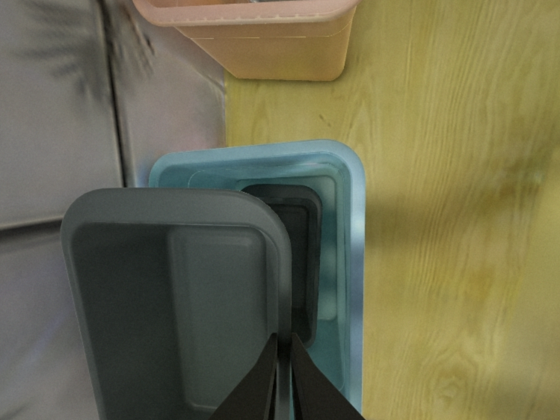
What's the depth to the spot at pixel (357, 54)?
29.4 cm
Does the spot at pixel (247, 196) lie beyond 5 cm of the camera? Answer yes or no.
yes
Compare the depth of the spot at pixel (505, 263) and the spot at pixel (72, 293); which is closer to the camera?
the spot at pixel (72, 293)
From the camera, how far is the spot at pixel (502, 37)?
25.4 cm
Work out how far the spot at pixel (410, 150) is from the camera's viewpoint.
29.7 cm
